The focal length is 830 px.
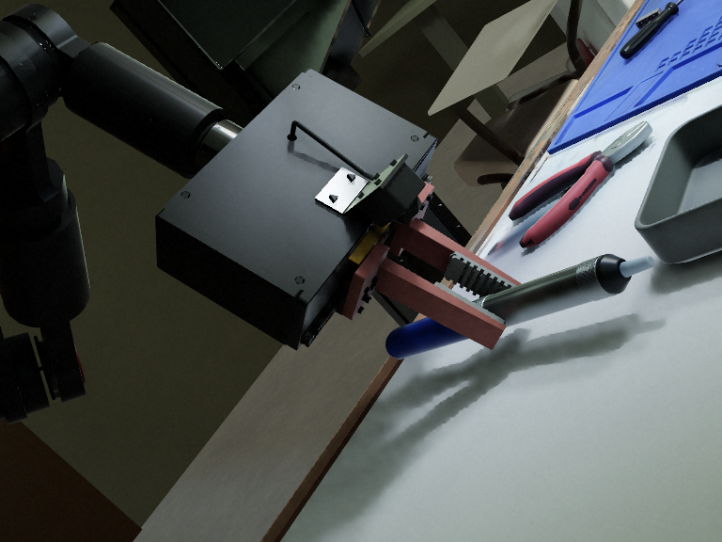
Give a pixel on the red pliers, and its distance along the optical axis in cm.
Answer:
(554,218), 50.5 cm

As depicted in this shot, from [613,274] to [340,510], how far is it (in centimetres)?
18.4

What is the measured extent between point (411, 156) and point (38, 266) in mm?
256

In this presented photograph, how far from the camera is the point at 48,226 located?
52.9cm

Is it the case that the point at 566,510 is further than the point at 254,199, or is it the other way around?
the point at 254,199

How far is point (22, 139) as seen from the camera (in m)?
0.47

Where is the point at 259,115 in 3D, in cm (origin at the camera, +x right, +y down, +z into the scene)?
(-5.5, -8.4, 44.9)

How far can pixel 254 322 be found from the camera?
1.376 ft

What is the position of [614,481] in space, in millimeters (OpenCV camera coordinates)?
(92, 76, 300)

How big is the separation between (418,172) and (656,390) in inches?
7.62

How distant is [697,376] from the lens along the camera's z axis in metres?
0.31

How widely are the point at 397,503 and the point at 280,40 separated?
0.65m

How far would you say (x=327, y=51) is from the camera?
89.7cm

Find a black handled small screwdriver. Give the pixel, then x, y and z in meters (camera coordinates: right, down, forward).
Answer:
[634,43], at (0.216, -0.179, 0.655)

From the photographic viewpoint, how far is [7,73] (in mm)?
434

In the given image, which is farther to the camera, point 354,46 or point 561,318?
point 354,46

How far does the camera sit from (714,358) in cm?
31.4

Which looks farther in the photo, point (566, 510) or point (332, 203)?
point (332, 203)

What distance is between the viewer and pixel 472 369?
447 millimetres
